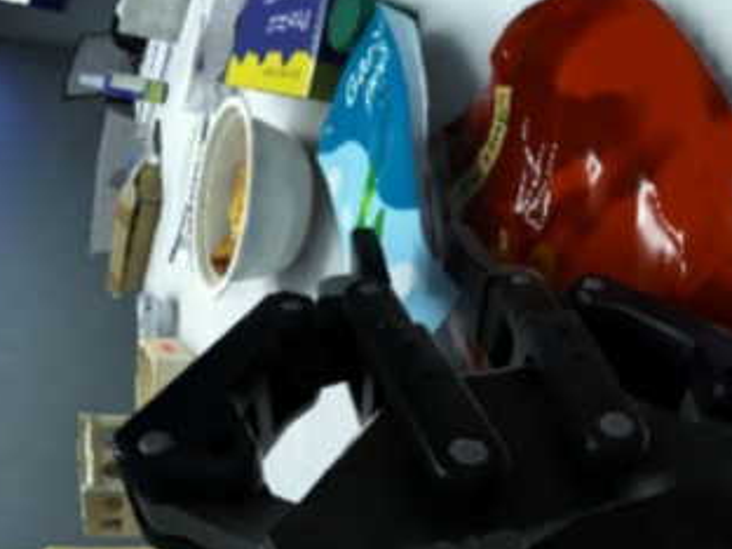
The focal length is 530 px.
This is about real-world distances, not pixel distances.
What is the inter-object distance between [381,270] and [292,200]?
9.17 inches

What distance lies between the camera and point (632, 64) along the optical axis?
145mm

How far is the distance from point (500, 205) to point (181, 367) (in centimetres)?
51.2

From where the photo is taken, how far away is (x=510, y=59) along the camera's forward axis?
7.41 inches

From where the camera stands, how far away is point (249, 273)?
0.374 meters

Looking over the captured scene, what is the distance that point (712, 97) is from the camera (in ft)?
0.416

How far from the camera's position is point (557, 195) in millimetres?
160

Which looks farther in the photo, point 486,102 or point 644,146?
point 486,102

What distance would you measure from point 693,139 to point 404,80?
4.62 inches

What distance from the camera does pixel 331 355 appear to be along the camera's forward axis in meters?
0.119

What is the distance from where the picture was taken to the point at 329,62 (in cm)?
30.8

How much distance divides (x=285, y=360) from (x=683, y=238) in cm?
11.2

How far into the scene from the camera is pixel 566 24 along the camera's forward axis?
163mm

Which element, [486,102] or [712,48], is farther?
[486,102]

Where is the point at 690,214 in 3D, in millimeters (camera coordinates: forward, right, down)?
(132, 92, -13)

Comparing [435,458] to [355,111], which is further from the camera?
[355,111]

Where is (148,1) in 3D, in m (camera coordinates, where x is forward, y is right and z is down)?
(0.918, -0.445, -0.544)
